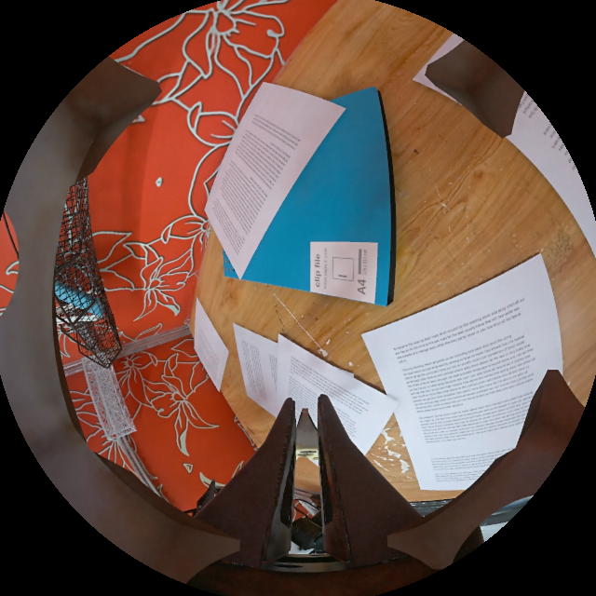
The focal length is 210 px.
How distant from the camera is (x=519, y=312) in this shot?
0.363 ft

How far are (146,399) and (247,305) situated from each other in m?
0.580

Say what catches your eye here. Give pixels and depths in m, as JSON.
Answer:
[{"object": "blue folder", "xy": [333, 200], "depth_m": 0.202}, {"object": "black wire basket", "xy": [72, 258], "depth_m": 0.152}, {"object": "white paper sheet", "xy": [210, 343], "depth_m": 0.598}]

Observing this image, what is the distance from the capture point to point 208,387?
713 mm

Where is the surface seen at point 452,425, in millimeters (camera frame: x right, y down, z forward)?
(177, 146, 167)

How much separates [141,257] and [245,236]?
11.87 inches

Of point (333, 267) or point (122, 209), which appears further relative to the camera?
point (122, 209)

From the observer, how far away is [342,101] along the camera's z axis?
0.160 metres

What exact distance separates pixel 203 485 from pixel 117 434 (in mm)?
333

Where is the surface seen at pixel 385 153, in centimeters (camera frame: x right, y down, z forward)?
(8.0, -13.3, 15.2)

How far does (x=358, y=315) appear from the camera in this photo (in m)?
0.236

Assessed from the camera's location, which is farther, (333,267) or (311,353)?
(311,353)

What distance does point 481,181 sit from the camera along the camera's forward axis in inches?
4.41

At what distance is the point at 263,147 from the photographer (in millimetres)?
254

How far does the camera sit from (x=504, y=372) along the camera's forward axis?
124mm

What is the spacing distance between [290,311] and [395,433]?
0.777ft

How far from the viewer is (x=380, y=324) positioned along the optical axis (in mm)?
219

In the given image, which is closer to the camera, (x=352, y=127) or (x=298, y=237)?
(x=352, y=127)
